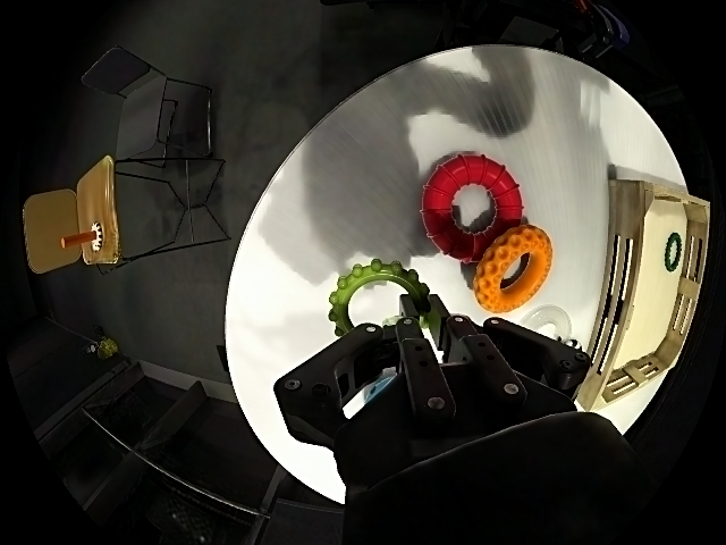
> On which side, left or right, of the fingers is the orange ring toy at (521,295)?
right
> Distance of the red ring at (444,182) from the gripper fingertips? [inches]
4 in
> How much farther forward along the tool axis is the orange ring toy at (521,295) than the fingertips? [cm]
4 cm
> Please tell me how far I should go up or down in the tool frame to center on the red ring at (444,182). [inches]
3 in up
